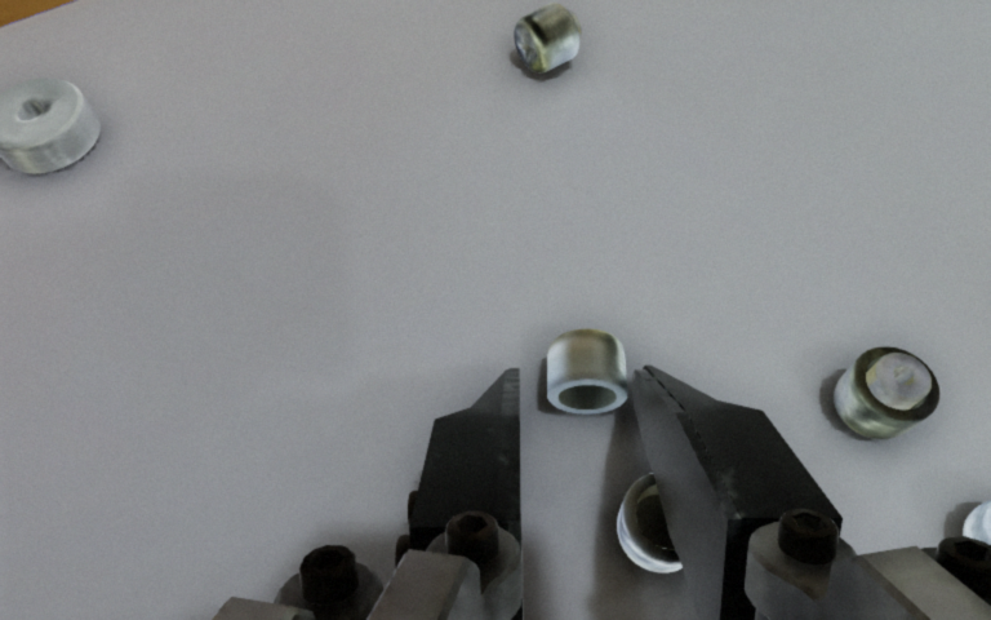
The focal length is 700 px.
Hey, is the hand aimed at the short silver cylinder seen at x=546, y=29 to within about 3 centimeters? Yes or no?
No.
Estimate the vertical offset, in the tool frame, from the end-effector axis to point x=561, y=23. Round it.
0.07 meters up.
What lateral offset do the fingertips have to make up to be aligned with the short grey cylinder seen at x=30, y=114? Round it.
0.13 meters to the left.
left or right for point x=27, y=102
Left.
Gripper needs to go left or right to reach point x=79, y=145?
Left.
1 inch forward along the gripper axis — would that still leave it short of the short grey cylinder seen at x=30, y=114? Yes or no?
Yes.
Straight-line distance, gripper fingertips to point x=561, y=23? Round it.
Roughly 0.09 meters.
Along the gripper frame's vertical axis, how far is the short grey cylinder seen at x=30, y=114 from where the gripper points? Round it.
0.05 meters up.
